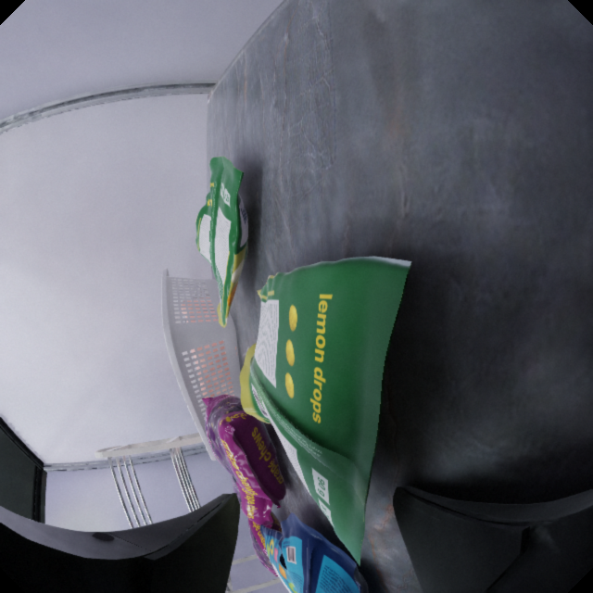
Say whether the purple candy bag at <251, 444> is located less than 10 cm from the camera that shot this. no
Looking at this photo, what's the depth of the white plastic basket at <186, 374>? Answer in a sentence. The camera is 38.1 cm from the white plastic basket at <186, 374>.
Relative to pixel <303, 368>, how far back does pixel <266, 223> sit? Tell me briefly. 11.0 cm more distance.
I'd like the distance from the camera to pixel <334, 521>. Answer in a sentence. I'd say 9.3 cm.
